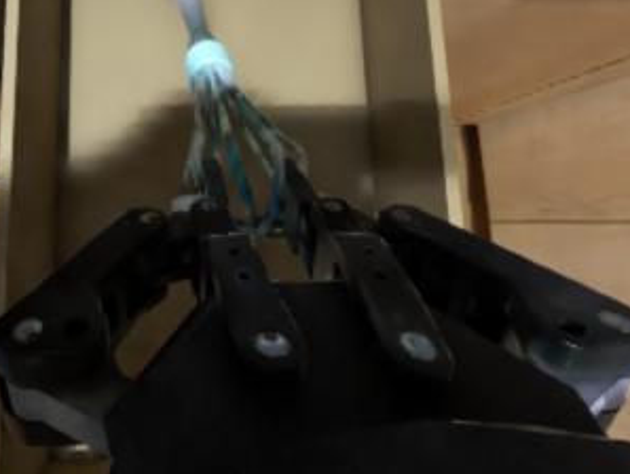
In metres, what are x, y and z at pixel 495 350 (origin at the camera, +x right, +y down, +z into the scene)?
(0.030, 0.019, 0.102)

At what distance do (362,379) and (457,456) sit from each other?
4.0cm

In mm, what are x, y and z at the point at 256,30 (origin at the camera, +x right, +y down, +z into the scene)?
(-47, -157, 298)

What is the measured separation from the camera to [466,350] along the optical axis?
0.328 feet

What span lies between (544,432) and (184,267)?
9.1cm

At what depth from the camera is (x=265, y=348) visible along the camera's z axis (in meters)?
0.078

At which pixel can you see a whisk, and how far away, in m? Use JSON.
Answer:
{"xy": [201, 47], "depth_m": 0.201}

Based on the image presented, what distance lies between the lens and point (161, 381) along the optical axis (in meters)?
0.075

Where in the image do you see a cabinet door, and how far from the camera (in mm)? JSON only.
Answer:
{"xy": [546, 34], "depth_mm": 556}

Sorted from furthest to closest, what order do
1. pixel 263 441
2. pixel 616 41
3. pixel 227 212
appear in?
pixel 616 41, pixel 227 212, pixel 263 441

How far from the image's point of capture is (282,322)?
0.276 ft

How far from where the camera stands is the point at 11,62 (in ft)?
0.565

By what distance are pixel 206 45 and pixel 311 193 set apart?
11.4cm

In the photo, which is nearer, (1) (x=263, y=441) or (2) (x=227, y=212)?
(1) (x=263, y=441)

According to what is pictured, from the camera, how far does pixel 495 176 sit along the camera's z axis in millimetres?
1040

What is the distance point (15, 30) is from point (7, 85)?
32 mm

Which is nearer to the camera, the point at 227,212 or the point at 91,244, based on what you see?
the point at 91,244

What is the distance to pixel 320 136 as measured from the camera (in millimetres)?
316

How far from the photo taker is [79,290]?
0.083 metres
